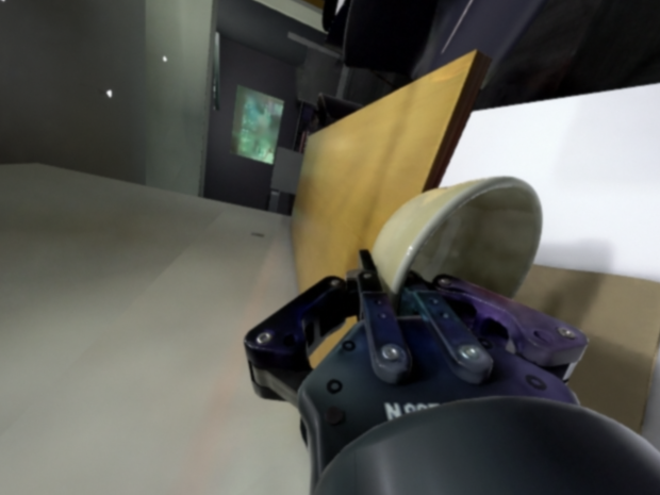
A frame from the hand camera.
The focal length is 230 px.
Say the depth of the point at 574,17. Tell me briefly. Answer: From where the picture was taken, the point at 574,17 is about 85.1 cm away.
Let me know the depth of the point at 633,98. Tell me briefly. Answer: The point at 633,98 lies at roughly 16.7 cm from the camera.
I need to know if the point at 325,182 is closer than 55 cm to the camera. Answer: no
